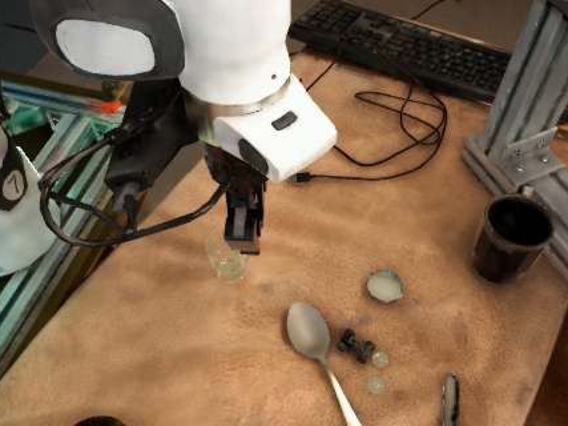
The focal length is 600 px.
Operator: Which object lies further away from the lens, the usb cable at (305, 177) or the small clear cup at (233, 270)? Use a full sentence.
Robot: Seen from the camera, of the usb cable at (305, 177) and the small clear cup at (233, 270) the further one is the usb cable.
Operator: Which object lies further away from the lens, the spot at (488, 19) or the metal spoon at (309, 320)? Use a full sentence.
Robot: Seen from the camera, of the spot at (488, 19) and the metal spoon at (309, 320) the further one is the spot at (488, 19).
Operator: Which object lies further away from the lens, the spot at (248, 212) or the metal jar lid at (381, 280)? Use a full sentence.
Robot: Seen from the camera, of the spot at (248, 212) and the metal jar lid at (381, 280) the further one is the metal jar lid at (381, 280).
